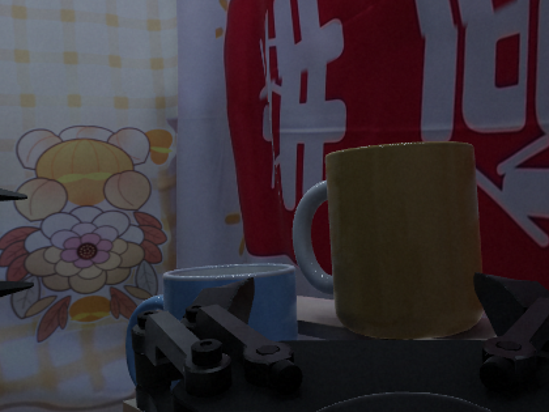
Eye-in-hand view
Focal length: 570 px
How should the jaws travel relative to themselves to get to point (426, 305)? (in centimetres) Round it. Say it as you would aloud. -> three centimetres to the right; three centimetres down; five centimetres forward
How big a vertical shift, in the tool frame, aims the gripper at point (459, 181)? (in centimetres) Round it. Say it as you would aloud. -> three centimetres up
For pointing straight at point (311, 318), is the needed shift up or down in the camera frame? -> down
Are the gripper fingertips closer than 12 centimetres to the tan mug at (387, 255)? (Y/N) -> Y
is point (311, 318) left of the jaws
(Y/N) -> Y
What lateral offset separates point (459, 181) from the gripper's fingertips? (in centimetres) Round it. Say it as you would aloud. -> five centimetres to the right
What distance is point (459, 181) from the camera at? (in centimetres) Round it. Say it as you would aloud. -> twenty-nine centimetres
